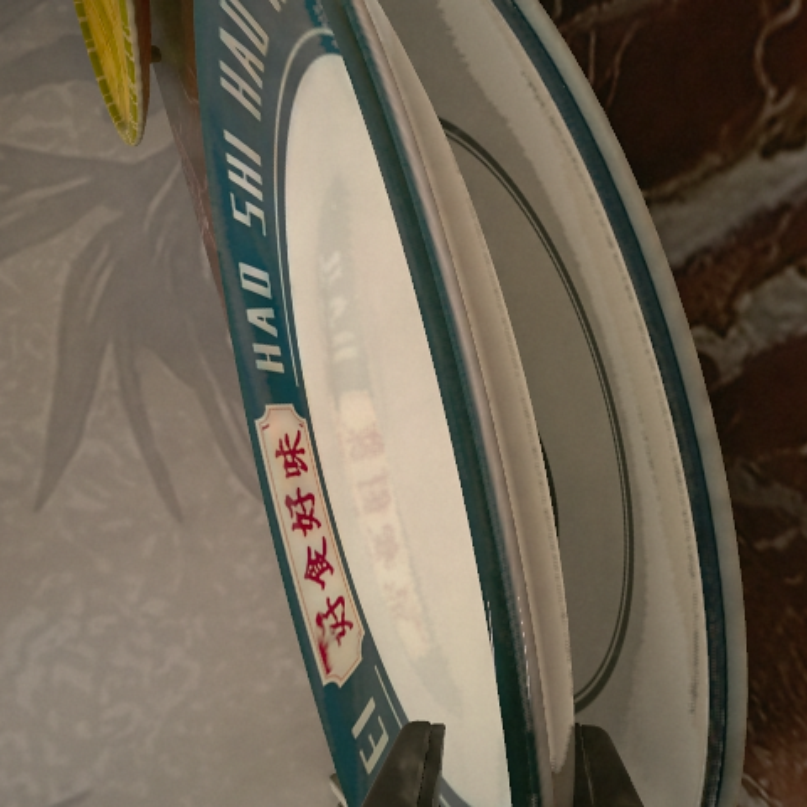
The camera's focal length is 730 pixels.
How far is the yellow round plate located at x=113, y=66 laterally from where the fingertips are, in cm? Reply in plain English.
The lateral offset of the yellow round plate located at x=113, y=66 from the gripper fingertips is 21 cm to the left.
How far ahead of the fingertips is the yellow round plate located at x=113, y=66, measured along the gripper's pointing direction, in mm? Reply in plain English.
The yellow round plate located at x=113, y=66 lies ahead of the gripper tips, along the gripper axis, by 353 mm.
